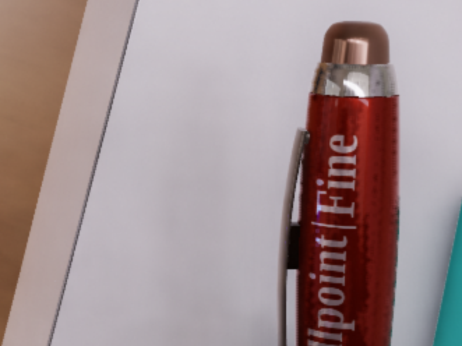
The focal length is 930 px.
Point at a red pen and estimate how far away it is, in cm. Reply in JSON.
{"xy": [356, 200], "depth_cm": 10.6}
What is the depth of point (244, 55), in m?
0.154
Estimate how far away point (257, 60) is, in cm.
15.5
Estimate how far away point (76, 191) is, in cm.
15.8
